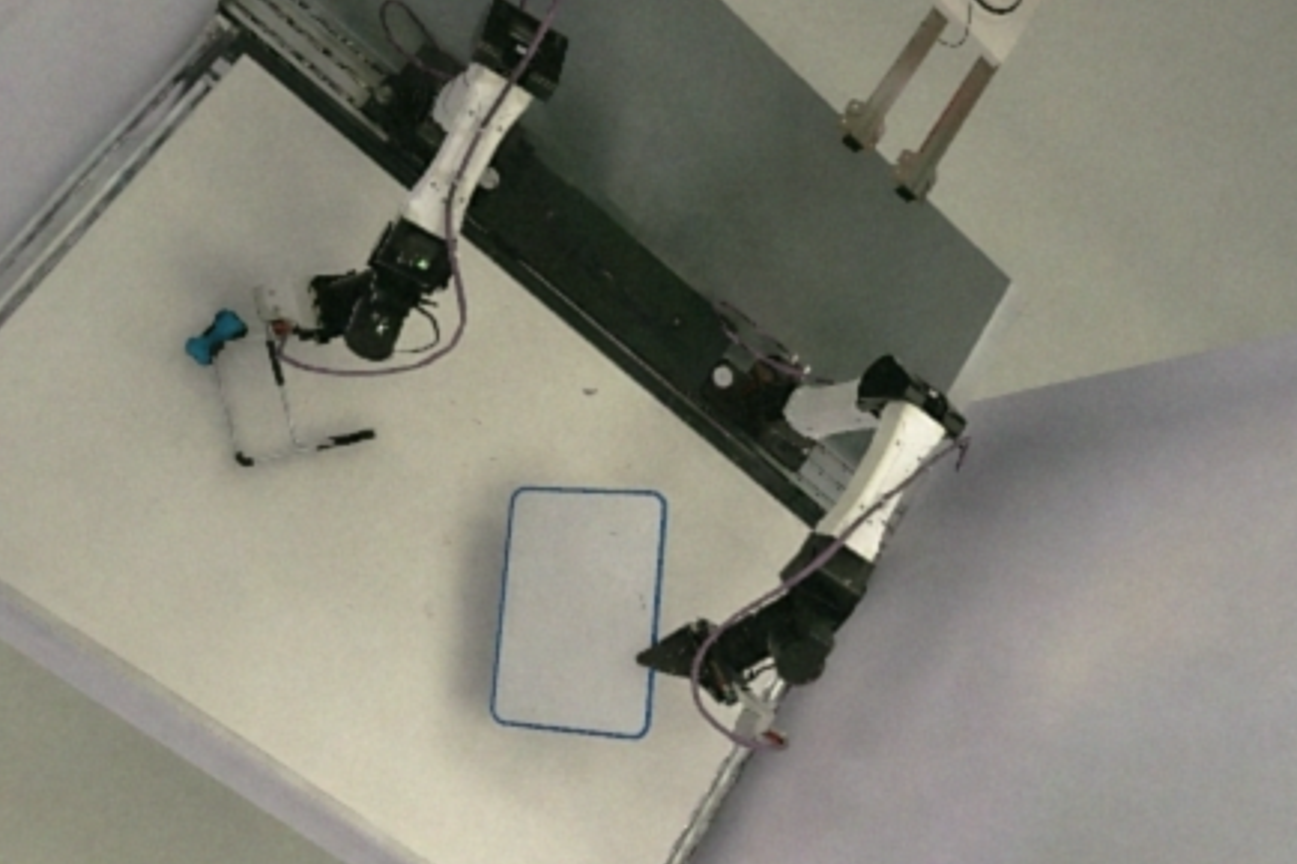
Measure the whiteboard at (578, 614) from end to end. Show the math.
Actual span ≈ 30.1 cm
Opposite edges: (569, 732), (588, 487)
Span in the image = √((588 − 569)² + (732 − 487)²) = 246 px
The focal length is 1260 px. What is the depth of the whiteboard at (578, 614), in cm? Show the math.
Depth = focal length × actual span / span in the image = 1260 × 30.1 / 246 = 154.2 cm
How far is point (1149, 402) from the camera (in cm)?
165.5
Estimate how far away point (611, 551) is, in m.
1.547
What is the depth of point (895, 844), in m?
1.496
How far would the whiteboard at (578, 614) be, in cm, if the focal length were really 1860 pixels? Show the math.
Depth = focal length × actual span / span in the image = 1860 × 30.1 / 246 = 227.6 cm
